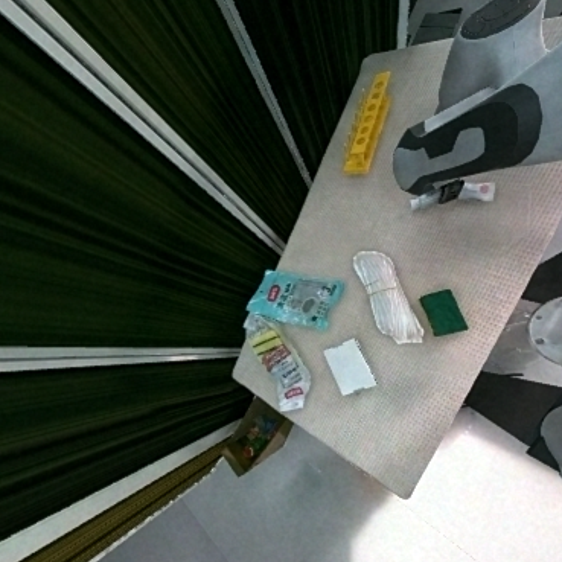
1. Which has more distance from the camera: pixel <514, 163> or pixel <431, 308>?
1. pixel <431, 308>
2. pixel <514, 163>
1. pixel <431, 308>
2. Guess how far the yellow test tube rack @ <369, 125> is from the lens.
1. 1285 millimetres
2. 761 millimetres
2. 761 millimetres
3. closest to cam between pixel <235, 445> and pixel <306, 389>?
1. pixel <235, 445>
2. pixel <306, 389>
2. pixel <306, 389>
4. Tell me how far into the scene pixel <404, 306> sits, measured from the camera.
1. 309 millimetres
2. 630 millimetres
2. 630 millimetres
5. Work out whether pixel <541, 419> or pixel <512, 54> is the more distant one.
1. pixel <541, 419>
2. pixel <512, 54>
1. pixel <541, 419>
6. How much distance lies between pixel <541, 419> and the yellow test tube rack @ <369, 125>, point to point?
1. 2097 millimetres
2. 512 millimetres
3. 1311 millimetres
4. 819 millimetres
4. 819 millimetres
